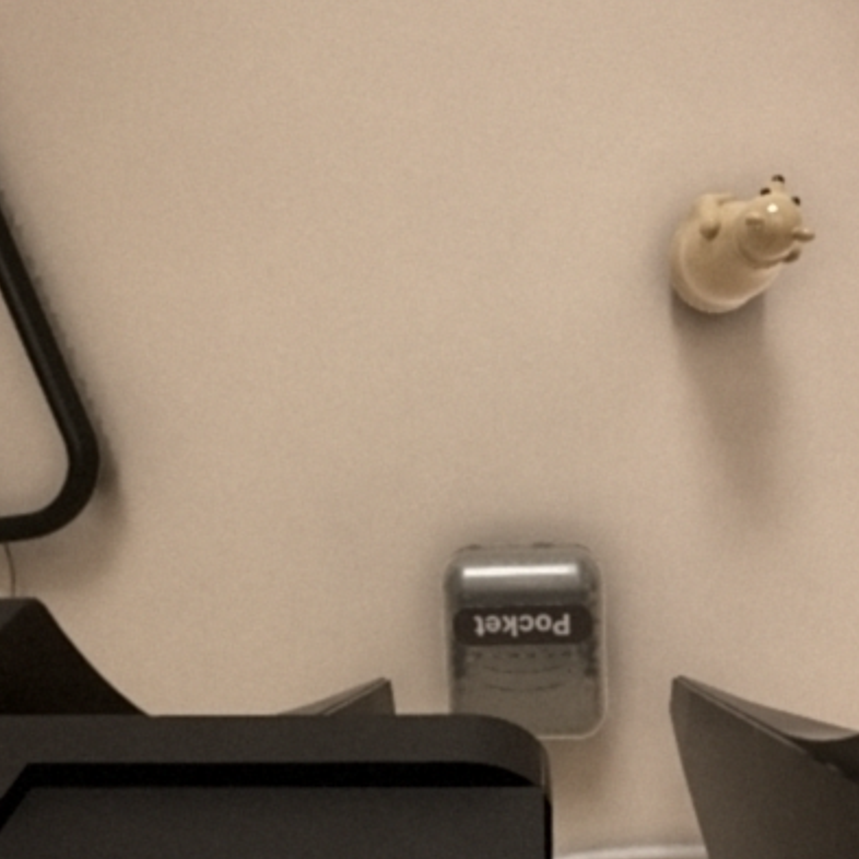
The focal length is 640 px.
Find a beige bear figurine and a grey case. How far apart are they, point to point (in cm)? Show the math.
Beige bear figurine: at (735, 234), depth ≈ 12.5 cm
Grey case: at (497, 648), depth ≈ 15.1 cm
Difference in the image plane ≈ 10.3 cm
Depth difference = 15.1 − 12.5 = 2.6 cm
Distance = √(difference in the image plane² + depth difference²) = √(10.3² + 2.6²) = 10.6 cm
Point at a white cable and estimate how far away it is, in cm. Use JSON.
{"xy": [606, 855], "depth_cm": 17.4}
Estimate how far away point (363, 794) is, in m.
0.035
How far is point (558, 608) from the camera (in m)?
0.149
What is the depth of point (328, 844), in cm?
3.3
